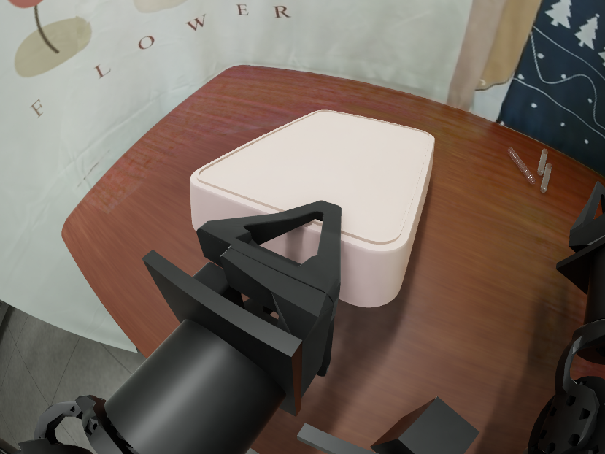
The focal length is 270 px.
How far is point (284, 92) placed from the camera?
0.50m

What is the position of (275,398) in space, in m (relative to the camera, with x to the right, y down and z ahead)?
(-0.010, 0.067, 0.091)

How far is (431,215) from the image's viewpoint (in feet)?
1.02

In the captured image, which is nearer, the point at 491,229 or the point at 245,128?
the point at 491,229

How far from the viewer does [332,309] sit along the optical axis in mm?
92

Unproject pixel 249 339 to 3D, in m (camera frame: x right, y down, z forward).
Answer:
(-0.015, 0.033, 0.073)

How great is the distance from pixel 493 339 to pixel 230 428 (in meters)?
0.28

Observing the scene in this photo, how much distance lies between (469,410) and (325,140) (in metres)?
0.31

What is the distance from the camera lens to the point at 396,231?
149mm

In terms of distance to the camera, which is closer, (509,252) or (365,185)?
(365,185)

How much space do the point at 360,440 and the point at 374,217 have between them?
0.694 ft

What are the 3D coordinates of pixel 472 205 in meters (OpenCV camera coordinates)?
(0.226, -0.025, 0.310)

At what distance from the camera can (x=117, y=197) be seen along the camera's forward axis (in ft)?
1.34

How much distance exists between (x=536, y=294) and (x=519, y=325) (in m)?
0.05

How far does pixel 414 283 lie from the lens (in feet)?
0.89

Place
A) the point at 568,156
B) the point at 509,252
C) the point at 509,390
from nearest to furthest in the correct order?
the point at 509,390 < the point at 509,252 < the point at 568,156

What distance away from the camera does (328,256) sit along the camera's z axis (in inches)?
4.25

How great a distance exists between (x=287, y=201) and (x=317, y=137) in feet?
0.40

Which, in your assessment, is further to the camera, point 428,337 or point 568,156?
point 568,156

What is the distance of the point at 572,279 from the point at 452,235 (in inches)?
6.40

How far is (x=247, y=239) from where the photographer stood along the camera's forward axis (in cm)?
11.5

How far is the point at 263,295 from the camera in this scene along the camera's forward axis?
101 millimetres

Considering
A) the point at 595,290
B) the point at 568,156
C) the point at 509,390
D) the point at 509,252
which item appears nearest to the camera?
the point at 595,290
